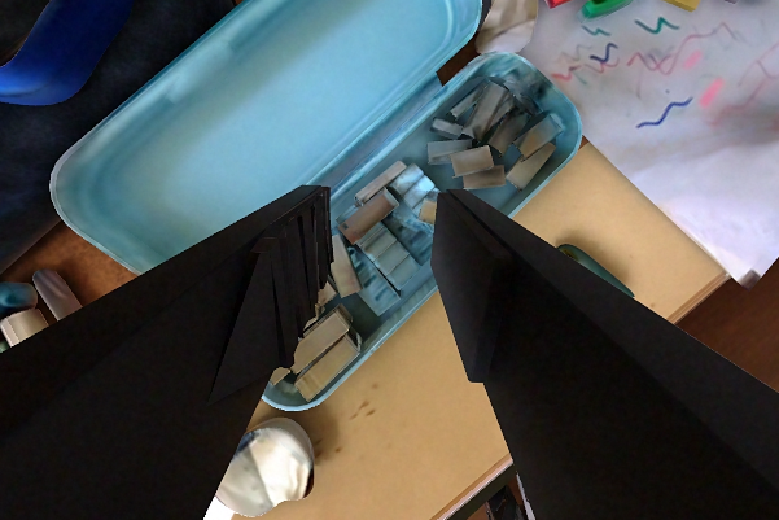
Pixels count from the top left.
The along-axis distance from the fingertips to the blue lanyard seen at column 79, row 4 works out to 0.9 in.
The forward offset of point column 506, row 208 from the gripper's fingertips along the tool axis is 2.2 in.
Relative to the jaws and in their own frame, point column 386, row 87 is 0.0 in right, 2.1 in up and 2.9 in forward.
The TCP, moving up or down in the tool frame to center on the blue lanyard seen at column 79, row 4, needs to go 2.8 in up.
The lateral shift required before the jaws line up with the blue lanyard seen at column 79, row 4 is 4.1 in left.
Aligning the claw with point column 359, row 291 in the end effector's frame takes 0.5 in left and 2.1 in down.
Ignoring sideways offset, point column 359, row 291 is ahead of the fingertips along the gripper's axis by 1.5 in.
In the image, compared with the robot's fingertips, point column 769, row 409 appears lower.
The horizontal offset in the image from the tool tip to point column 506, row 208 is 2.7 in right.
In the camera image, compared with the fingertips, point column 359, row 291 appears lower.
